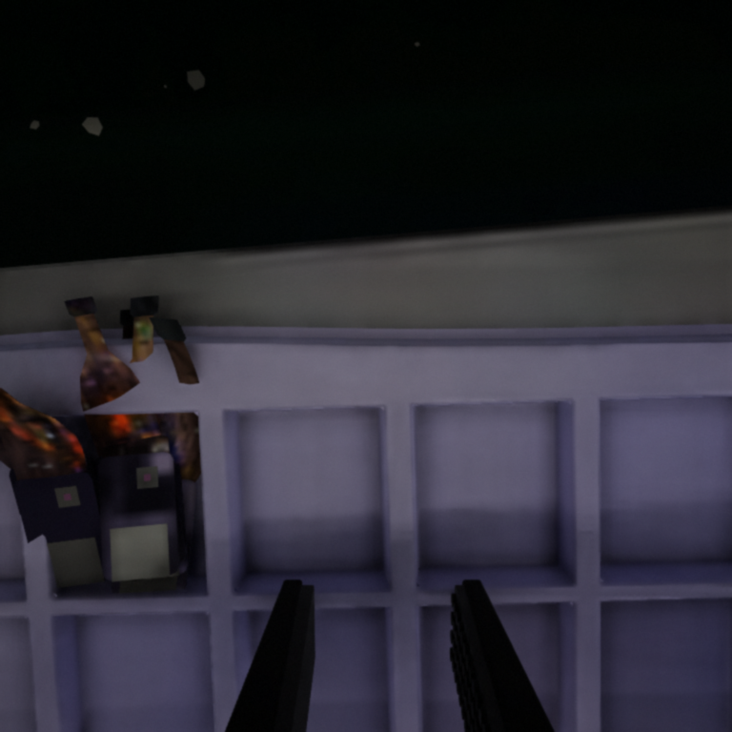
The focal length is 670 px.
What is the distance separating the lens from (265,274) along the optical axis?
20.5 cm

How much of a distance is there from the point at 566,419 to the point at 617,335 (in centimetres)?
3.1

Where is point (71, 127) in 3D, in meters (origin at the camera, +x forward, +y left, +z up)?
(0.209, 0.092, 0.075)

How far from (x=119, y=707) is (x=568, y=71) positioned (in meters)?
0.246

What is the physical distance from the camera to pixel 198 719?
0.703 feet

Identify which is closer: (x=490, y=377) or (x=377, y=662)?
(x=490, y=377)

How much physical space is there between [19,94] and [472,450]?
17.9 cm

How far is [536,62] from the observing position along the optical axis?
206 mm

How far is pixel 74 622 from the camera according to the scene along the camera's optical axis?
0.211 meters

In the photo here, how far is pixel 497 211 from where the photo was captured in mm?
210

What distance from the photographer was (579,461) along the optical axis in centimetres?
19.4

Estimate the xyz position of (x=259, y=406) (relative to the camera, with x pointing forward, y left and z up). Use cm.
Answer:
(19.3, 3.1, -1.2)

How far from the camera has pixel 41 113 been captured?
0.209 m

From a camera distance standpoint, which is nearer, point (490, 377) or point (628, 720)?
point (490, 377)

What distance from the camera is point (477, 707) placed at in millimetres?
124

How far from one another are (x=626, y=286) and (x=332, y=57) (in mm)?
115
